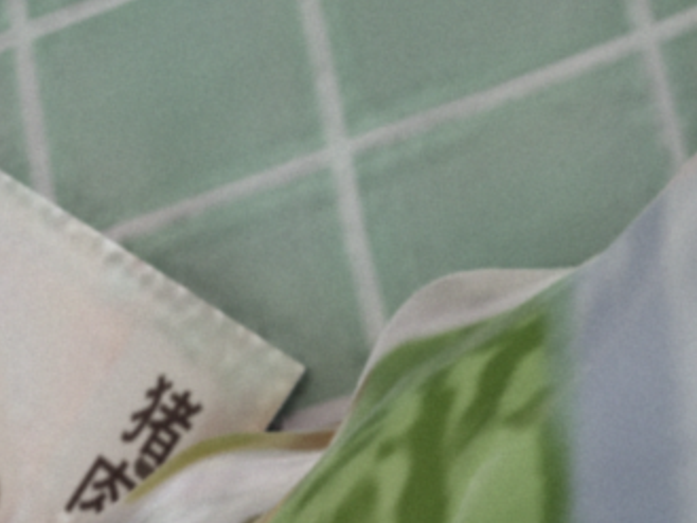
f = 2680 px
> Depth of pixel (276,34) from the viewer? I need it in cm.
About 39 centimetres
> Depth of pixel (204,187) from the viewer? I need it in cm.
About 39 centimetres
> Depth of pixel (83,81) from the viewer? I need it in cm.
About 41 centimetres
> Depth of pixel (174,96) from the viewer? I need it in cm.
About 40 centimetres
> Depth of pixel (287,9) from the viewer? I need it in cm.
About 39 centimetres
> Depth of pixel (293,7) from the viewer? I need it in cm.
About 39 centimetres
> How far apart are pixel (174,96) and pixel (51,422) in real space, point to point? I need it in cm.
About 5 centimetres
